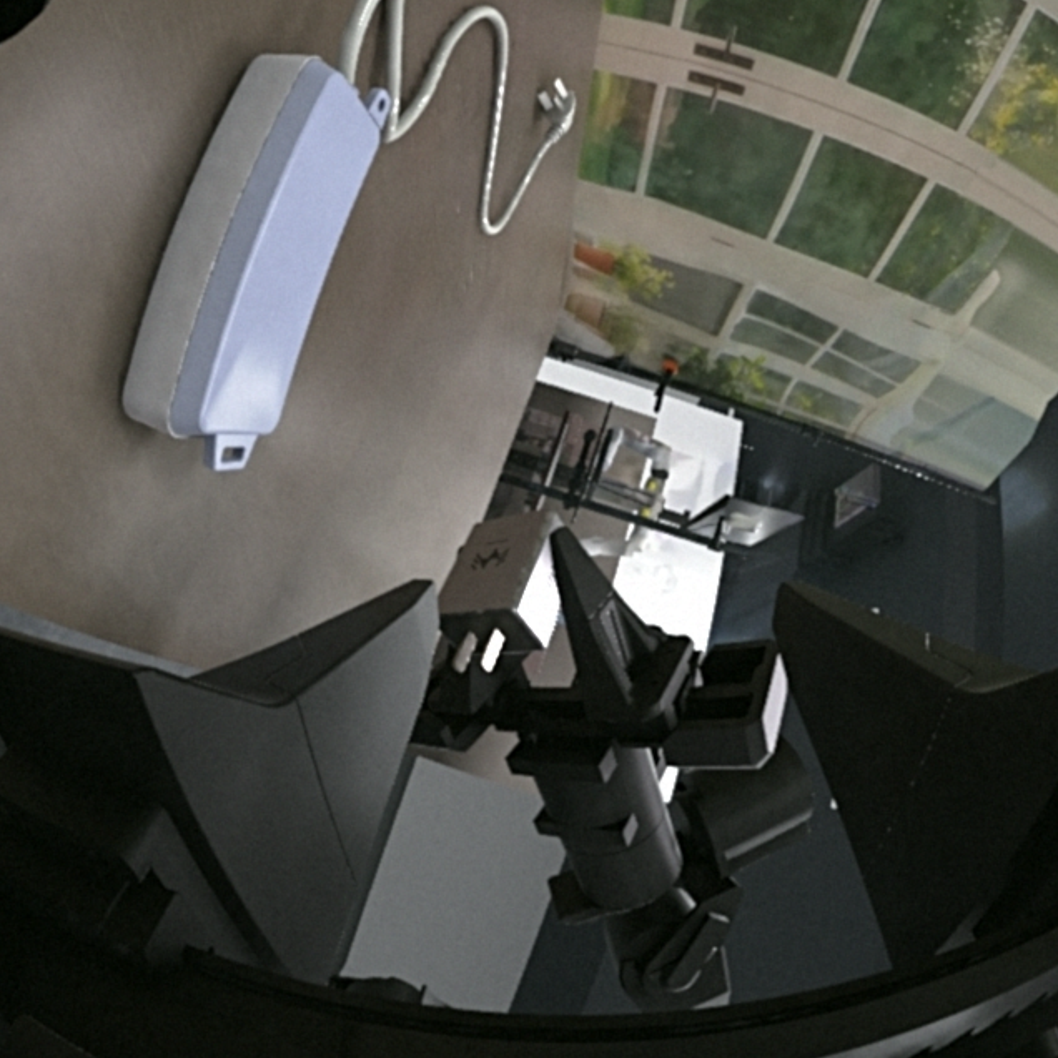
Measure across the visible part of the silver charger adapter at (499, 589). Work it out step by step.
Real size ≈ 4.6 cm
Opposite edges: (441, 587), (557, 592)
Size in the image = sqrt((557 - 441)^2 + (592 - 587)^2) = 116 px
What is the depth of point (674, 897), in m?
0.261
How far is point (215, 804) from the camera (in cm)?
4.1
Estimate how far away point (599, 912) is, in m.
0.245
